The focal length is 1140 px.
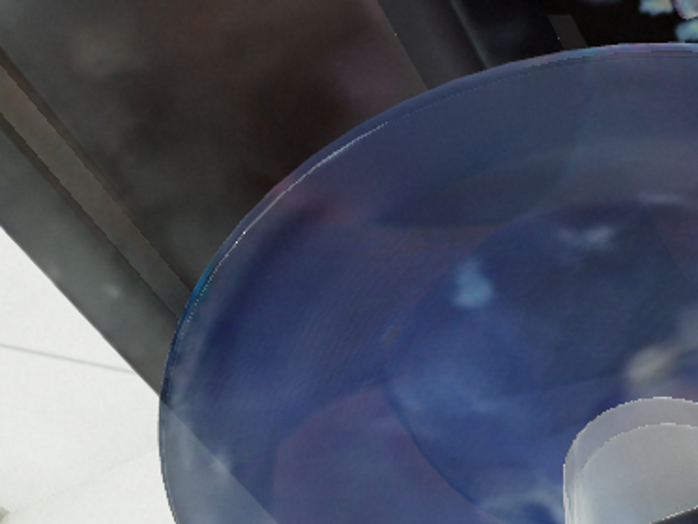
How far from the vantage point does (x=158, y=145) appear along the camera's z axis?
0.298m

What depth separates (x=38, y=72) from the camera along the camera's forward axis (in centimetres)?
29.0

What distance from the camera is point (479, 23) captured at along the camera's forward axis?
0.953 feet

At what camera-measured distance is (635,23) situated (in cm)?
36.9

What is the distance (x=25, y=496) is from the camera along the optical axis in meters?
1.532

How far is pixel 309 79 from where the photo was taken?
0.284 m

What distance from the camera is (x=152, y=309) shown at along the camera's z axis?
1.041 feet

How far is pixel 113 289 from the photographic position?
1.032 ft

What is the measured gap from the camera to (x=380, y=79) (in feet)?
0.924
